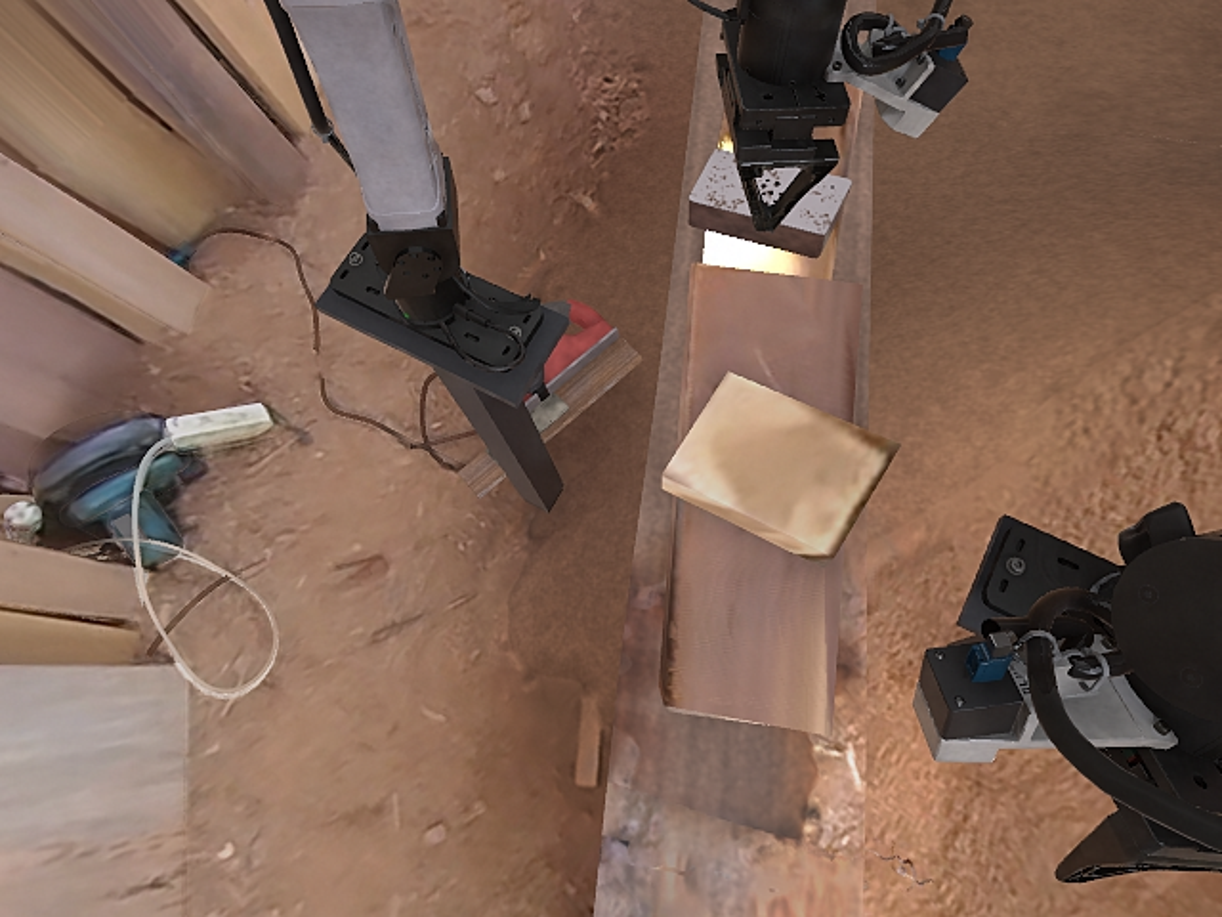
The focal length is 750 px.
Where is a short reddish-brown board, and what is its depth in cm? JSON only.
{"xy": [776, 658], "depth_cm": 53.2}
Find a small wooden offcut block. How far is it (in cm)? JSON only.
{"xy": [749, 484], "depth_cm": 54.1}
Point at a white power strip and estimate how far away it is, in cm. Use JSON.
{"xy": [228, 430], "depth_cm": 124.9}
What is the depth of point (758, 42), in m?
0.432
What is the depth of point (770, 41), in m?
0.427
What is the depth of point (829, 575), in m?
0.548
